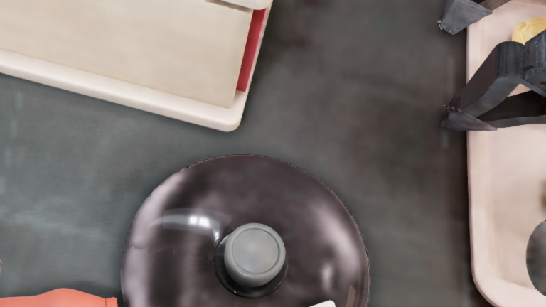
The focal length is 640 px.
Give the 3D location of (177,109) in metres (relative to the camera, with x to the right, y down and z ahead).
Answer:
(-0.048, -0.022, 0.321)

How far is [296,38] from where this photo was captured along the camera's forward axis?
36.5 centimetres

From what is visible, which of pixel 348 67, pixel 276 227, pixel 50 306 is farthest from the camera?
pixel 348 67

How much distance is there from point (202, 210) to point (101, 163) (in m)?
0.057

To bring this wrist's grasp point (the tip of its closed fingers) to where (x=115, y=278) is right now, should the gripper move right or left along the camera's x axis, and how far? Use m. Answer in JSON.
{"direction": "left", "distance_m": 0.069}

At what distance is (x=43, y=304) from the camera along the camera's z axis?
25.4 cm

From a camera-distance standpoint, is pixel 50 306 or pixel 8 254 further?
pixel 8 254

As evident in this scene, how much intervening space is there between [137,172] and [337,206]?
0.098 m

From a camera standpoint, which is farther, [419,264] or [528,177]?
[528,177]

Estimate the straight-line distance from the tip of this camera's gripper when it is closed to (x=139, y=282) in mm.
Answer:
210

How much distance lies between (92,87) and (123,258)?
8.9 cm

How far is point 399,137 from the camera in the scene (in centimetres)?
34.7

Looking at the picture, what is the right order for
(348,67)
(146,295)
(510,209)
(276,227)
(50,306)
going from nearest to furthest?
(50,306) → (146,295) → (276,227) → (510,209) → (348,67)

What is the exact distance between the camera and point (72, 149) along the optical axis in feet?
1.026

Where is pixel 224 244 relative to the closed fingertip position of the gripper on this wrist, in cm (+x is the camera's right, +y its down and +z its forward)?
(-2.0, 3.3, 20.7)

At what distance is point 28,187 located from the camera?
30.1 cm

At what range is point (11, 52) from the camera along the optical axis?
31.9cm

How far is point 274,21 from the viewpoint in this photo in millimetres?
368

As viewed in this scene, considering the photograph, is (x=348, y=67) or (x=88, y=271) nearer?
(x=88, y=271)

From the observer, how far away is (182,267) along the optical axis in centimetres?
28.3

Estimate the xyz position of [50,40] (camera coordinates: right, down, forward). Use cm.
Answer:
(-10.4, -5.3, 30.2)

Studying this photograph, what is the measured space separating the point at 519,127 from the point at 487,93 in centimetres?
8.6

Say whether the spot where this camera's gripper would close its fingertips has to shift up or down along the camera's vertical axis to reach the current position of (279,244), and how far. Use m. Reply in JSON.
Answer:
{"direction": "down", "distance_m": 0.031}

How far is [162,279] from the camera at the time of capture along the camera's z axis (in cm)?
27.9

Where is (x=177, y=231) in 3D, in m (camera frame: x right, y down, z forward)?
(-0.043, 0.035, 0.290)

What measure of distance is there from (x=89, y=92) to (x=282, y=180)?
10.6 centimetres

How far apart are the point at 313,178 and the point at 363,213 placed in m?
0.032
